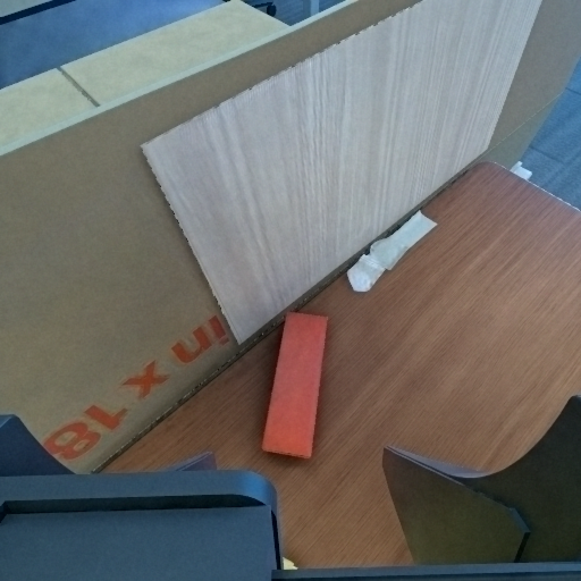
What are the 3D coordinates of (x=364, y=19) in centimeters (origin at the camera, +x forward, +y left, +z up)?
(14.9, -3.3, 11.9)

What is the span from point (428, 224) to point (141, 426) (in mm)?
262

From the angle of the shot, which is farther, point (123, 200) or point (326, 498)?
point (326, 498)

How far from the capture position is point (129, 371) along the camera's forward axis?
0.18 meters

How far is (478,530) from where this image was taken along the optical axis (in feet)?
0.25

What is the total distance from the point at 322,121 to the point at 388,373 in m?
0.16

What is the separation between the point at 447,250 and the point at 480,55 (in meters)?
0.13

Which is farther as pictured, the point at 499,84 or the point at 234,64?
the point at 499,84

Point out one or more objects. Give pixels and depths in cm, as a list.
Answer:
- red block (300,356): 21.7 cm

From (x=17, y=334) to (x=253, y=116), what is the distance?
12.3 centimetres

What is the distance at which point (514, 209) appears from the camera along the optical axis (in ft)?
0.96

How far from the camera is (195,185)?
0.453ft

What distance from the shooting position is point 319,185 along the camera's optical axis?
190 mm

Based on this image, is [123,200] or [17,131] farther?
[17,131]

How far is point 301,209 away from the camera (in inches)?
7.54

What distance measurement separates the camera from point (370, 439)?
0.669 ft

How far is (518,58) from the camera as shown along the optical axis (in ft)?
0.86

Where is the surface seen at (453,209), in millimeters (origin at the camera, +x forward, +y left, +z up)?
(294, -142, 71)
